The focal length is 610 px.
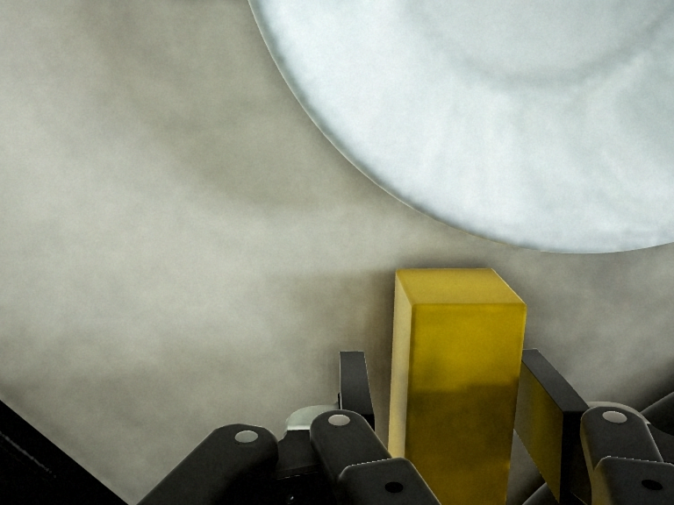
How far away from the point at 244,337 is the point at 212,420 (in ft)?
0.093

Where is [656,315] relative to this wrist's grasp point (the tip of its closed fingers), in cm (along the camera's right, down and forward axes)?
(6.4, -1.8, 0.7)

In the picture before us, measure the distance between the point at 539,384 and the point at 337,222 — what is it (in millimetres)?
64

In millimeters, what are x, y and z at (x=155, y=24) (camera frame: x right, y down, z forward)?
(-44, -55, 147)

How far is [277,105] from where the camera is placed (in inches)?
6.07

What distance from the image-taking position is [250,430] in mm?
118

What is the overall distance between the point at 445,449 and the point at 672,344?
0.079m

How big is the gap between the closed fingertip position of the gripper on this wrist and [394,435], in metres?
0.019

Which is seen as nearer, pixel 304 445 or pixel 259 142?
pixel 304 445

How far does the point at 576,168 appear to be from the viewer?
134 millimetres

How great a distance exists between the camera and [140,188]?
0.158 meters

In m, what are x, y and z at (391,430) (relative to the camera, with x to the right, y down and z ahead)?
(0.016, 0.051, 0.176)

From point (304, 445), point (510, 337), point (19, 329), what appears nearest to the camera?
point (304, 445)

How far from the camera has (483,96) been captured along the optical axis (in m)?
0.146

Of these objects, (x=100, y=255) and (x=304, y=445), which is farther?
(x=100, y=255)

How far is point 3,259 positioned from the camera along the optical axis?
0.162 meters

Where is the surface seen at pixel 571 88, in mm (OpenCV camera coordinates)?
(57, -40, 149)

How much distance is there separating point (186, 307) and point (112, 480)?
6.2 centimetres

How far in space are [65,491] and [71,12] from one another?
141 millimetres

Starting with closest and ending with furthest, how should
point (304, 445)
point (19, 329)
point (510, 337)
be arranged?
point (304, 445)
point (510, 337)
point (19, 329)

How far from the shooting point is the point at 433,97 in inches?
5.39

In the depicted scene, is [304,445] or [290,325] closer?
[304,445]

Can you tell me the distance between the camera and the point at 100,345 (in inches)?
6.72

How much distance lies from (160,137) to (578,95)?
4.08 inches

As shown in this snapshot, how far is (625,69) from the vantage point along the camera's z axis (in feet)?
0.487

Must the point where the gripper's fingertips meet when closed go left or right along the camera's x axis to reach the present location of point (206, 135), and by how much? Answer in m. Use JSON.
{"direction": "left", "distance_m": 0.061}
